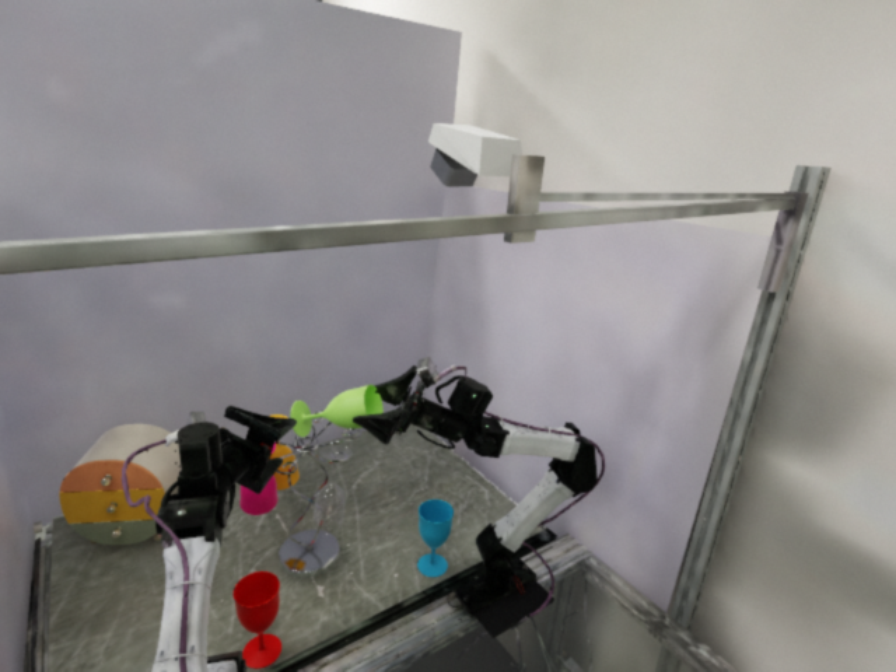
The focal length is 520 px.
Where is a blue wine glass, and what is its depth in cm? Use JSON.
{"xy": [433, 535], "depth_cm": 119.8}
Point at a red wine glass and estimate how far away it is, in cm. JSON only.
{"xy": [263, 590], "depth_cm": 103.5}
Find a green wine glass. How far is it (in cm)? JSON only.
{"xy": [349, 408], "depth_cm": 99.1}
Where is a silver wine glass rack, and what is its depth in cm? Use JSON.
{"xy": [297, 552], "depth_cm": 126.6}
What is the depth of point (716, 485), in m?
1.081
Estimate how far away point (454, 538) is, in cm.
137.3
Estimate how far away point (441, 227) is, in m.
0.464
